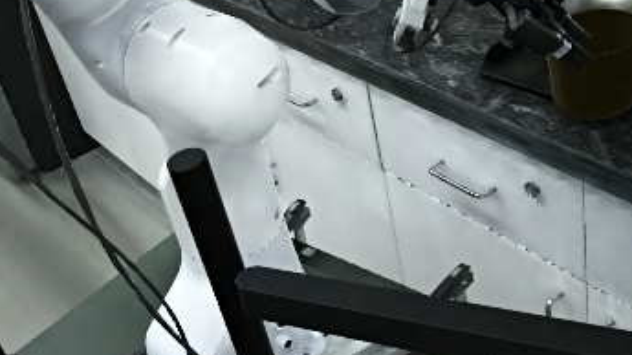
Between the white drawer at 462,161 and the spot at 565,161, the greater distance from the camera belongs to the white drawer at 462,161.
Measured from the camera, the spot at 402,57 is 1.357 m away.
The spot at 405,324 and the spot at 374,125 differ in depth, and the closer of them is the spot at 405,324.
